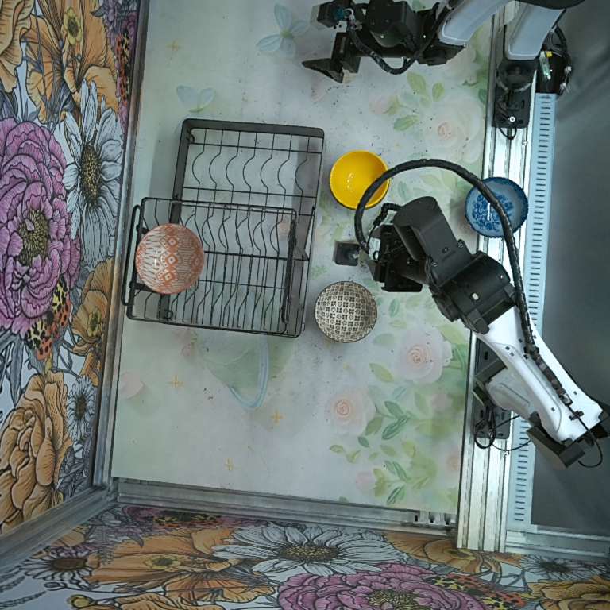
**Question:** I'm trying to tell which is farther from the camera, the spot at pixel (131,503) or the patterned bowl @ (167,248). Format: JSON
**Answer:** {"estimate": "spot at pixel (131,503)"}

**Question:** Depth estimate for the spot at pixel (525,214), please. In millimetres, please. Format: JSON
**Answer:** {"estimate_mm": 1190}

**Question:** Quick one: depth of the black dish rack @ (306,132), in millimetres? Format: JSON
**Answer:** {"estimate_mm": 1241}

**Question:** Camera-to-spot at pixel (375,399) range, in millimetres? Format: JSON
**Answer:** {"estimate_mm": 1246}

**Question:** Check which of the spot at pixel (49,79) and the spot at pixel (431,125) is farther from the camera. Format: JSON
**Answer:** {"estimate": "spot at pixel (431,125)"}

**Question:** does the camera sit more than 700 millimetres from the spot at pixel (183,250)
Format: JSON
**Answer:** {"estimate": true}

